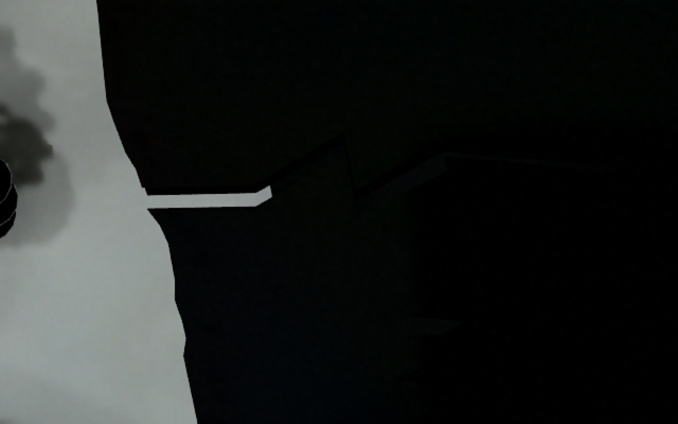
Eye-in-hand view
Depth reading at the spot at (338, 404)?
Answer:
Roughly 9.5 cm
Would you say the spot at (517, 94) sits under 20 cm away from the camera?
Answer:
Yes
For this image, determine the depth of the spot at (379, 104).
Answer:
Roughly 8.4 cm
How far away from the viewer does the spot at (192, 29) sit?
Answer:
Roughly 9.1 cm
Please report the distance between the lens and the spot at (505, 208).
Answer:
Roughly 8.6 cm
Give me the depth of the spot at (386, 354).
Answer:
Roughly 9.1 cm
What's the range from the camera to the spot at (132, 138)?
Answer:
Roughly 8.5 cm
